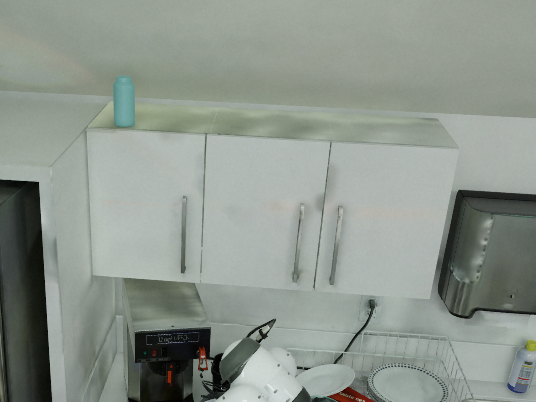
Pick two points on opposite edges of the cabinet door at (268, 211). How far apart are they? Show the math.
Physical size ≈ 33.7 cm
Opposite edges: (204, 207), (321, 216)
Size in pixels = √((321 - 204)² + (216 - 207)²) = 117 px
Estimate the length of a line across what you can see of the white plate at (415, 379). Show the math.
Physical size ≈ 26.3 cm
Opposite edges: (369, 376), (448, 396)
Size in pixels = √((448 - 369)² + (396 - 376)²) = 81 px
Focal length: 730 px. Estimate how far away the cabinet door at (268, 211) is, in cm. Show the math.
Distance = focal length · physical size / size in pixels = 730 · 33.7 / 117 = 210.3 cm
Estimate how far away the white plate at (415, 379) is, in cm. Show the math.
Distance = focal length · physical size / size in pixels = 730 · 26.3 / 81 = 237.0 cm
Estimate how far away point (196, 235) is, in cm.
215.3
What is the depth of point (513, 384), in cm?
256.1
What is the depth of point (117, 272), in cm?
223.5
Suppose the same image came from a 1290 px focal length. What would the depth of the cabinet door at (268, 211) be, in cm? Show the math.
Distance = focal length · physical size / size in pixels = 1290 · 33.7 / 117 = 371.6 cm
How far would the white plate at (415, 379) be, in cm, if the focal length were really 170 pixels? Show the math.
Distance = focal length · physical size / size in pixels = 170 · 26.3 / 81 = 55.2 cm
